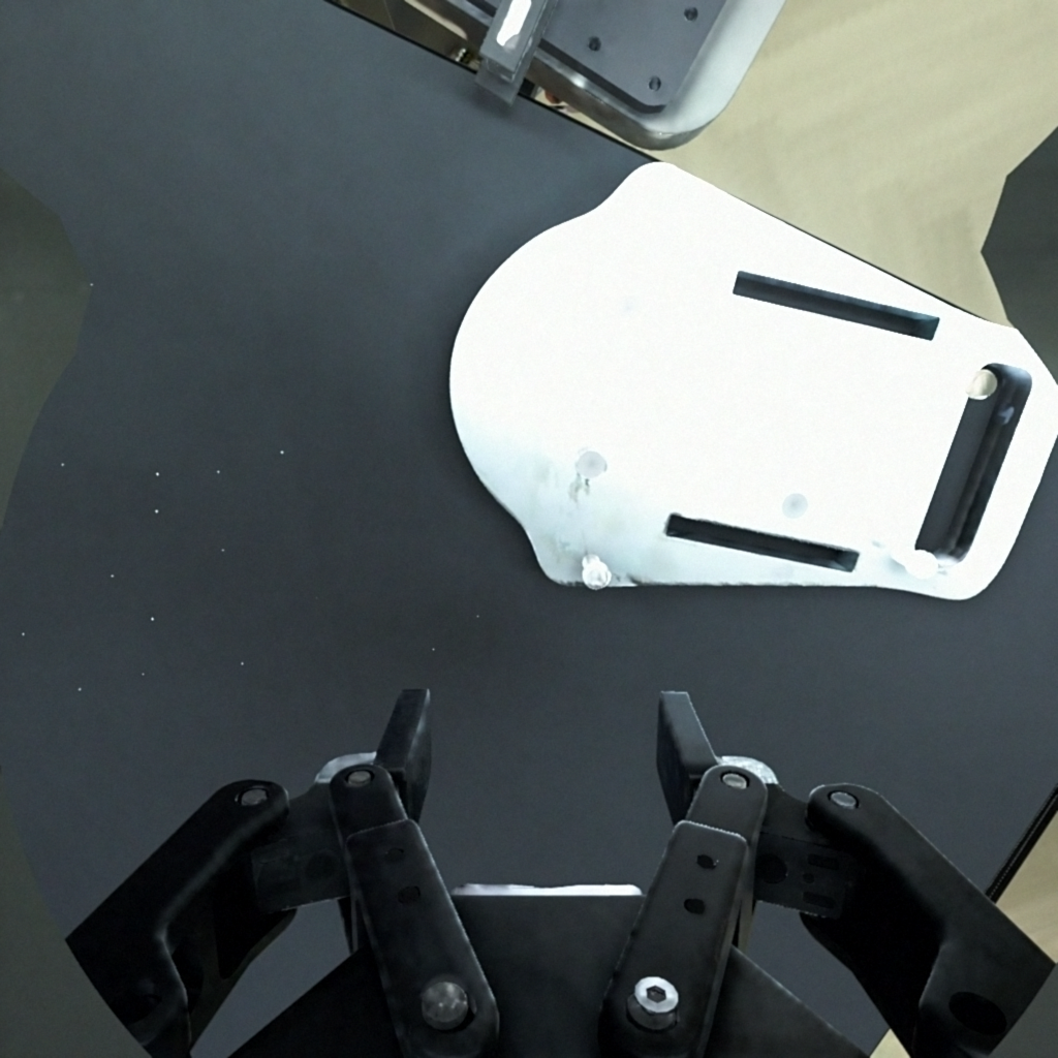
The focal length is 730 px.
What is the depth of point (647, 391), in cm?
32.6
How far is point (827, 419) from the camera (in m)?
0.33
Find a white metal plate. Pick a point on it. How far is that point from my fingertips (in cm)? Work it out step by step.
Where the fingertips would meet: at (543, 716), depth ≈ 18.8 cm
White metal plate: at (657, 410), depth ≈ 32.8 cm
Ahead = object depth - fingertip depth = 32.8 - 18.8 = 14.0 cm
Right of the fingertips ≈ 5.4 cm
Down from the fingertips ≈ -10.2 cm
Total distance = sqrt(ahead^2 + right^2 + down^2) = sqrt(14.0^2 + 5.4^2 + (-10.2)^2) = 18.1 cm
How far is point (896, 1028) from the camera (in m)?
0.11
